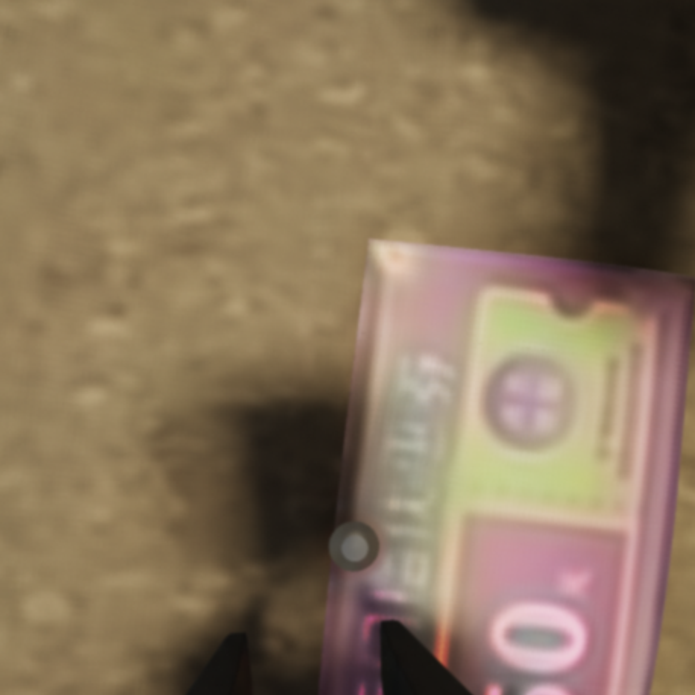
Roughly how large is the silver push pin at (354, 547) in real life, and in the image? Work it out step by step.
Actual span ≈ 1.0 cm
Opposite edges: (354, 522), (354, 571)
Apparent span = 571 - 522 = 49 px
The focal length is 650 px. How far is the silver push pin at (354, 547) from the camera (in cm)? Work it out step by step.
Depth = focal length · actual span / apparent span = 650 · 1.0 / 49 = 13.3 cm
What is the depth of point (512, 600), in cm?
14.0
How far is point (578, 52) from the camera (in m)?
0.139
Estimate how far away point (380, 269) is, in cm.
13.7
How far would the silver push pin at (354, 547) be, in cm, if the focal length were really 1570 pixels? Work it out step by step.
Depth = focal length · actual span / apparent span = 1570 · 1.0 / 49 = 32.0 cm
